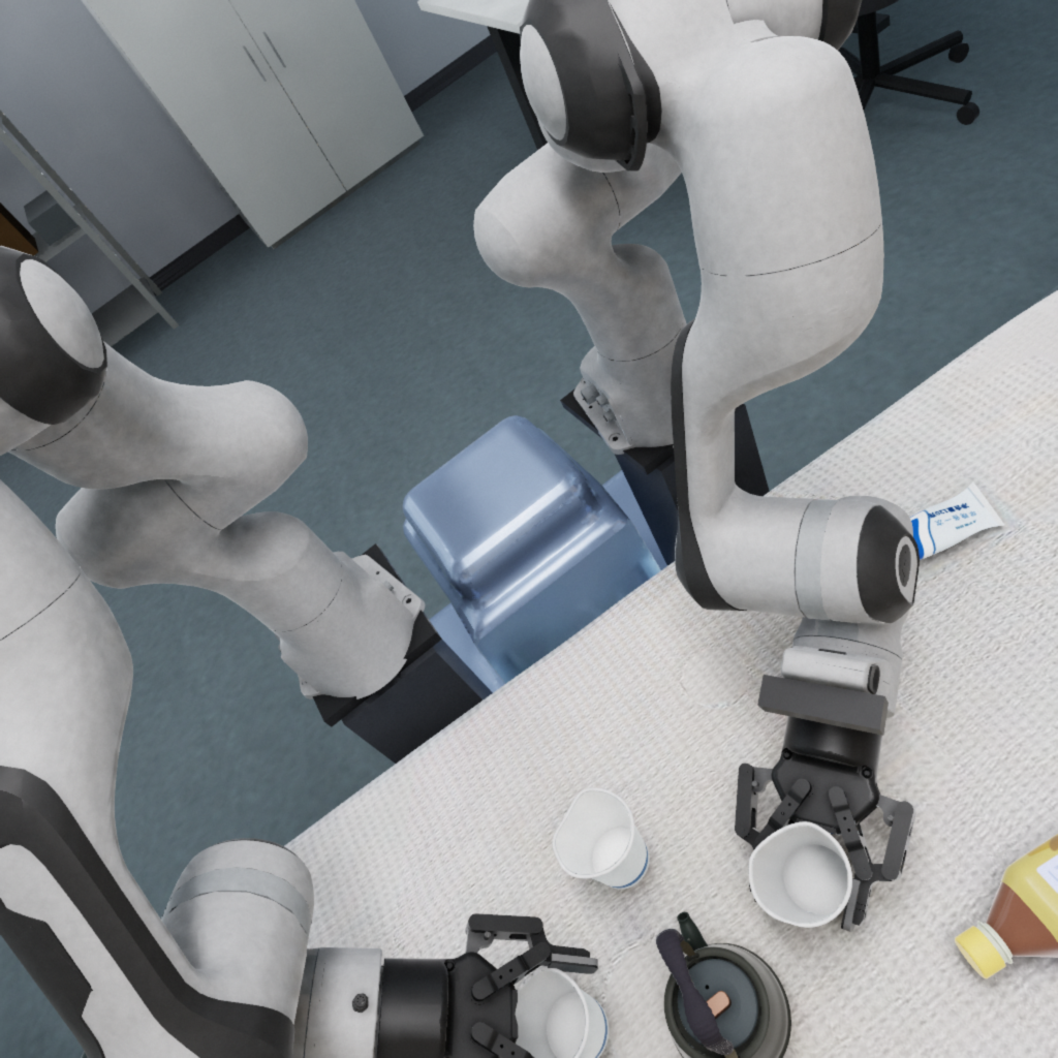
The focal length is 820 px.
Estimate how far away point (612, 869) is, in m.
0.674
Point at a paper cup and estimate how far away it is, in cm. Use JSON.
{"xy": [615, 843], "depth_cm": 76.6}
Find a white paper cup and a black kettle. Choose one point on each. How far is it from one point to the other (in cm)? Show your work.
White paper cup: at (806, 859), depth ≈ 68.5 cm
Black kettle: at (776, 1005), depth ≈ 61.5 cm
Difference in the image plane ≈ 9.4 cm
Depth difference = 68.5 - 61.5 = 7.0 cm
Distance = √(difference in the image plane² + depth difference²) = √(9.4² + 7.0²) = 11.7 cm
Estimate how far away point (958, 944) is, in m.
0.600
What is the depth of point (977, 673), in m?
0.738
